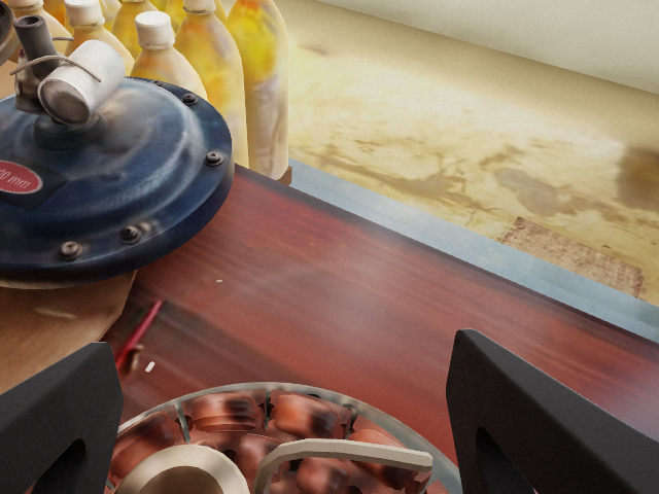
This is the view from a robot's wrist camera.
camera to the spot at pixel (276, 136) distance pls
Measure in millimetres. 652
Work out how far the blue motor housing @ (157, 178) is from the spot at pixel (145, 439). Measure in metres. 0.162
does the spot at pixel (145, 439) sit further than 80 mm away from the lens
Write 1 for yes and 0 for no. 1
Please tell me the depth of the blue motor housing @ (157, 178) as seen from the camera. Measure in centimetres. 27.3
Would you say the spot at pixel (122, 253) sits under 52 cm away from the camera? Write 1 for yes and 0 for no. 1
